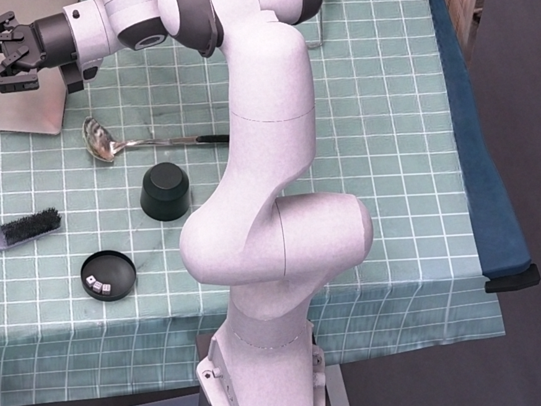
Estimate the real-world distance between the black dice cup at (162, 198) and the silver ladle at (91, 139). (in m) Just the number. -> 0.18
the camera and the brush at (44, 225) less than 7 m apart? -> Yes
What's the camera's distance to the surface at (234, 150)? (in m) Just the number. -> 2.76
How far is the brush at (44, 225) to the surface at (178, 307)? (in m) Just the number. -> 0.24
Depth estimate for the black round tray at (123, 269), please. (in m) Just the number. -> 3.20
Estimate depth: the black dice cup at (162, 198). (in m) Just the number. -> 3.22
How far apart are the surface at (168, 317) and the black round tray at (123, 269) in real space, point to point? (in m) Just the number. -> 0.10
More than 7.5 m between the camera and the surface at (46, 190)? -> No
